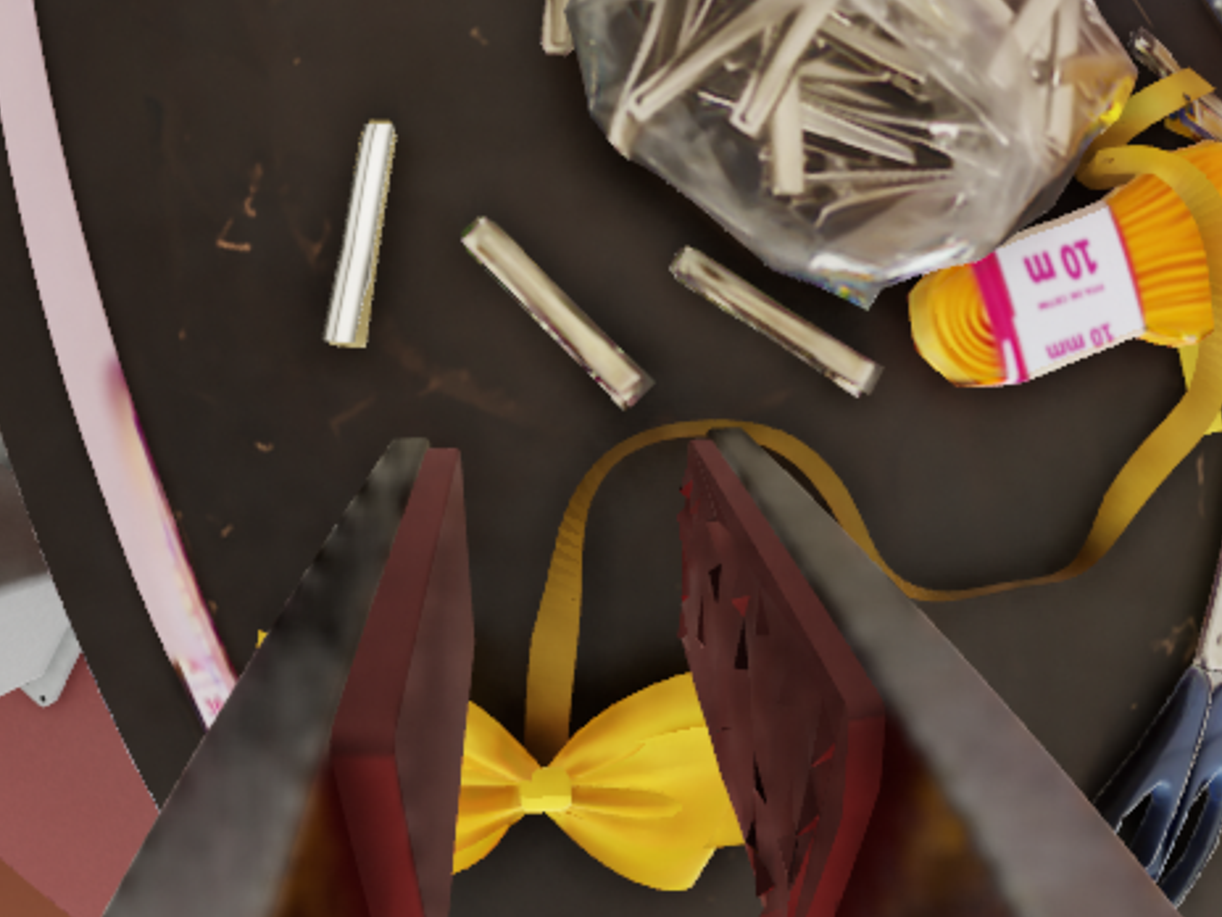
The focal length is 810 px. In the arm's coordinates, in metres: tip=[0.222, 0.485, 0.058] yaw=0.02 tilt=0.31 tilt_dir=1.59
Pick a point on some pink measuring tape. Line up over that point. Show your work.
Pink measuring tape: at (82, 322)
Spot straight below the gripper: (554, 494)
Gap right in the picture ≈ -0.098 m
Gap up in the picture ≈ 0.040 m
Picture right, in the arm's axes = (cos(yaw), sin(yaw)) = (cos(0.02), sin(0.02)) = (1.000, 0.020)
Picture up, in the arm's axes = (-sin(yaw), cos(yaw)) = (-0.020, 1.000)
Move = gap right × picture right + gap up × picture up = -0.098 × (1.000, 0.020) + 0.040 × (-0.020, 1.000) = (-0.099, 0.038) m
Target = tip + move = (0.222, 0.485) + (-0.099, 0.038) = (0.123, 0.523) m
Length of the move = √((-0.099)² + 0.038²) = 0.106 m
Lined up to begin with (within 0.02 m)? 0.106 ≥ 0.02, so no
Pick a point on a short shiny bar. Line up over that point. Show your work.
Short shiny bar: at (364, 235)
Spot straight below the gripper: (554, 494)
Gap right in the picture ≈ -0.034 m
Gap up in the picture ≈ 0.051 m
Picture right, in the arm's axes = (cos(yaw), sin(yaw)) = (cos(0.02), sin(0.02)) = (1.000, 0.020)
Picture up, in the arm's axes = (-sin(yaw), cos(yaw)) = (-0.020, 1.000)
Move = gap right × picture right + gap up × picture up = -0.034 × (1.000, 0.020) + 0.051 × (-0.020, 1.000) = (-0.035, 0.050) m
Target = tip + move = (0.222, 0.485) + (-0.035, 0.050) = (0.187, 0.535) m
Length of the move = √((-0.035)² + 0.050²) = 0.061 m
Lined up to begin with (within 0.02 m)? 0.061 ≥ 0.02, so no
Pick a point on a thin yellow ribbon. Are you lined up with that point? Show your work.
Thin yellow ribbon: at (554, 678)
Spot straight below the gripper: (554, 494)
Gap right in the picture ≈ -0.002 m
Gap up in the picture ≈ -0.035 m
Picture right, in the arm's axes = (cos(yaw), sin(yaw)) = (cos(0.02), sin(0.02)) = (1.000, 0.020)
Picture up, in the arm's axes = (-sin(yaw), cos(yaw)) = (-0.020, 1.000)
Move = gap right × picture right + gap up × picture up = -0.002 × (1.000, 0.020) + (-0.035) × (-0.020, 1.000) = (-0.001, -0.035) m
Target = tip + move = (0.222, 0.485) + (-0.001, -0.035) = (0.221, 0.450) m
Length of the move = √((-0.001)² + (-0.035)²) = 0.035 m
Lined up (within 0.02 m)? 0.035 ≥ 0.02, so no
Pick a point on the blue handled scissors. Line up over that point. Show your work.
Blue handled scissors: at (1170, 768)
Spot straight below the gripper: (554, 494)
Gap right in the picture ≈ 0.151 m
Gap up in the picture ≈ -0.072 m
Picture right, in the arm's axes = (cos(yaw), sin(yaw)) = (cos(0.02), sin(0.02)) = (1.000, 0.020)
Picture up, in the arm's axes = (-sin(yaw), cos(yaw)) = (-0.020, 1.000)
Move = gap right × picture right + gap up × picture up = 0.151 × (1.000, 0.020) + (-0.072) × (-0.020, 1.000) = (0.152, -0.069) m
Target = tip + move = (0.222, 0.485) + (0.152, -0.069) = (0.374, 0.416) m
Length of the move = √(0.152² + (-0.069)²) = 0.167 m
Lined up to begin with (within 0.02 m)? 0.167 ≥ 0.02, so no
